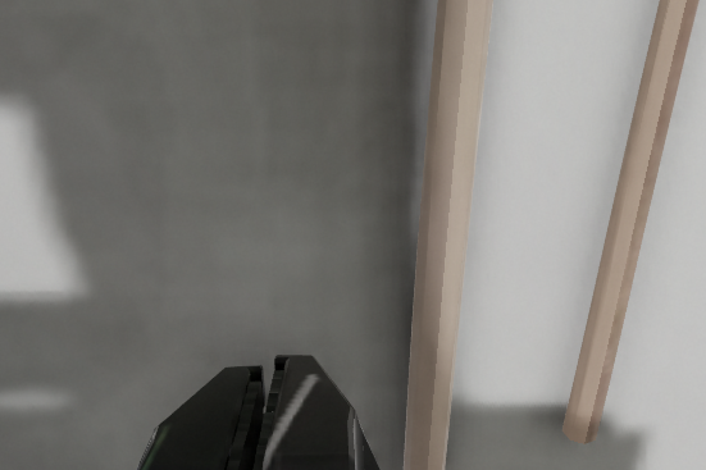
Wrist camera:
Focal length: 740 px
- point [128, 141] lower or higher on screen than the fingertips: higher
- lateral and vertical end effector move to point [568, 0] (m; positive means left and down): (-0.035, -0.043)
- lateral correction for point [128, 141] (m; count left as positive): 0.020
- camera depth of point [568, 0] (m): 0.088
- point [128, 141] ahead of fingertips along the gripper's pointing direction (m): 0.020
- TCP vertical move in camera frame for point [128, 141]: up
